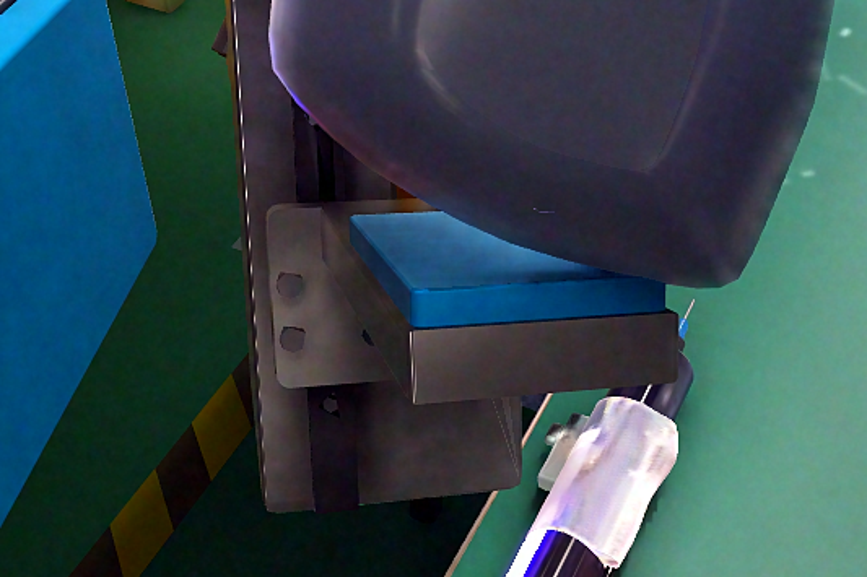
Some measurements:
Question: Tell me the along-axis distance from the gripper's tips to the surface at (451,408). Give it in millimetres. Just the number.
Answer: 72

Question: What's the z-distance of the glue dispenser rod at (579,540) from the camera? Give it in millimetres. Just the number.
Answer: 358

Question: I need to line up with the surface at (265,43). How far sideways? Give it in millimetres. Just the number. Count right as positive.
Answer: -43

Question: In this wrist-cam shot, is the glue dispenser rod on the left or the right side of the fingers?
Answer: right

